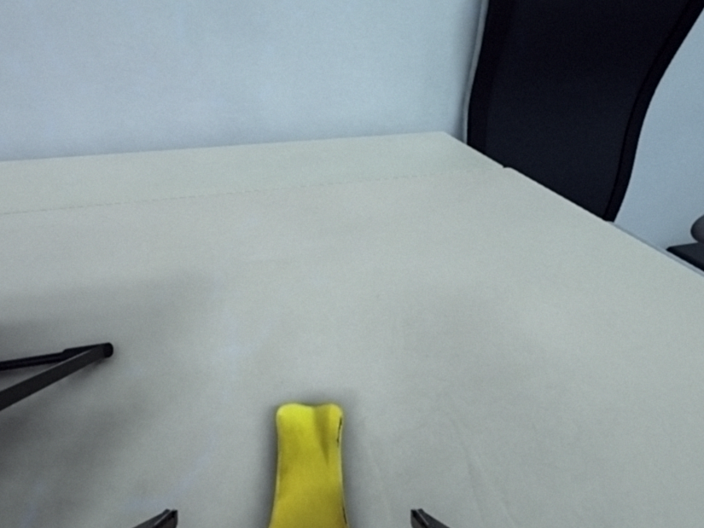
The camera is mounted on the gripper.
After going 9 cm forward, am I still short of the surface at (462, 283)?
yes
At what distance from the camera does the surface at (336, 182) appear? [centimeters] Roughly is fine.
40 cm
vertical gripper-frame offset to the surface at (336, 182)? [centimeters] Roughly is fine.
23 cm up
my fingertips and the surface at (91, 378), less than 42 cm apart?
yes
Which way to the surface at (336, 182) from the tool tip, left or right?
right
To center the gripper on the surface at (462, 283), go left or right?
right
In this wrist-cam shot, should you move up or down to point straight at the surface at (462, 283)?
up
